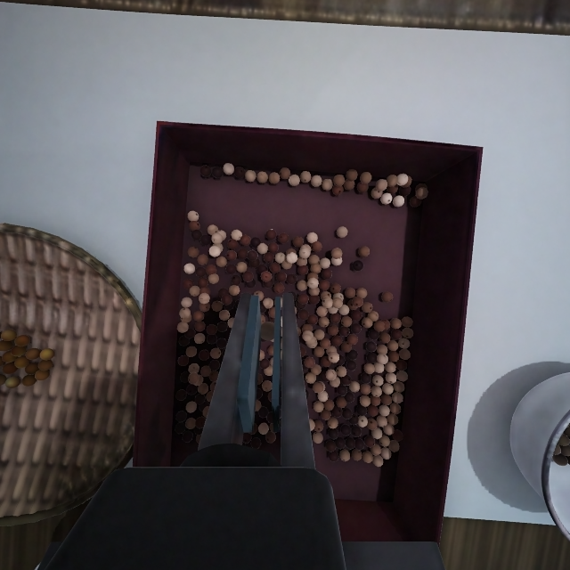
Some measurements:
Which is further off, the point at (312, 135) or the point at (367, 82)? Answer in JSON.
=> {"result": "point at (367, 82)"}
Find the depth of the point at (343, 200). Measure in inches. Answer in JSON.
=> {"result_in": 7.9}
More than 5 inches between the camera and the point at (473, 32)? Answer in JSON.
=> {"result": true}
I'm checking: the point at (394, 444) further than 20 inches from the camera? Answer in JSON.
=> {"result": false}
Does the point at (210, 116) lie beyond 10 inches of the camera? Answer in JSON.
=> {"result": false}
